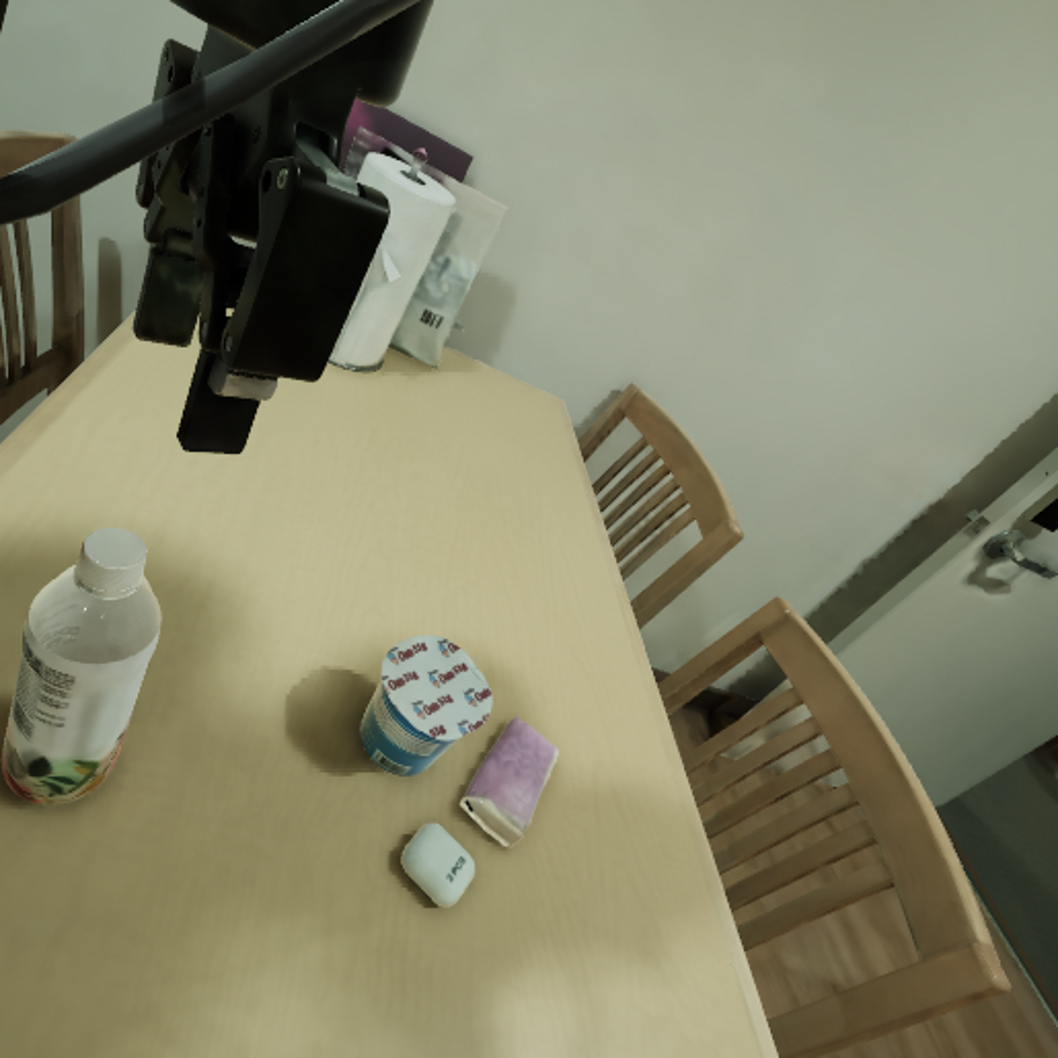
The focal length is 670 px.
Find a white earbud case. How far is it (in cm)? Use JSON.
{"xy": [430, 851], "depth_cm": 50.0}
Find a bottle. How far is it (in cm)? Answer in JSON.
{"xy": [77, 664], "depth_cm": 34.6}
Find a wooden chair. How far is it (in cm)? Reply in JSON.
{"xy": [857, 728], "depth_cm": 80.0}
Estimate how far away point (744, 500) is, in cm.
164.8
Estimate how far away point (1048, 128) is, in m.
1.18
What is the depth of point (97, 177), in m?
0.09
